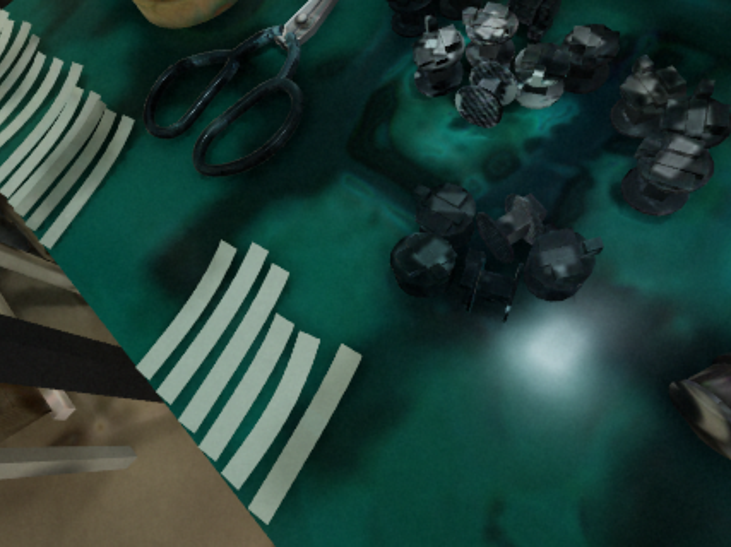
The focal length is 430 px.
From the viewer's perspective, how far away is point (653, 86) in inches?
8.43

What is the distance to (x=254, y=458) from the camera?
209 millimetres

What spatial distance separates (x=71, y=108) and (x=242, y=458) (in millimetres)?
288

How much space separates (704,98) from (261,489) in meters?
0.277

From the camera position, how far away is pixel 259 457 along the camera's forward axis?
8.23 inches

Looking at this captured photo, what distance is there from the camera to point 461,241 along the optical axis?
22.8 cm

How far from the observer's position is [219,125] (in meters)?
0.285

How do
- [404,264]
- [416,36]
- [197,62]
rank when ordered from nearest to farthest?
1. [404,264]
2. [416,36]
3. [197,62]

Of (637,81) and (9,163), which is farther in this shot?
(9,163)

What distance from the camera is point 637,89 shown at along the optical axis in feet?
0.709

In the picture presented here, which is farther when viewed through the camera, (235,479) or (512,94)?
(512,94)

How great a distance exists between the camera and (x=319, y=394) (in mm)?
212

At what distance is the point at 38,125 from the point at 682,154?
41.6 cm

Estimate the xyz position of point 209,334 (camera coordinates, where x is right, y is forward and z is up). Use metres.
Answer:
(-0.085, 0.238, -0.033)

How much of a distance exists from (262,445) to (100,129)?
9.87 inches

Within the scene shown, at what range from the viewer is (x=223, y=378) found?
0.746 feet

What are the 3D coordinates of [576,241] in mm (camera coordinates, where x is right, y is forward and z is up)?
(94, 195, 14)
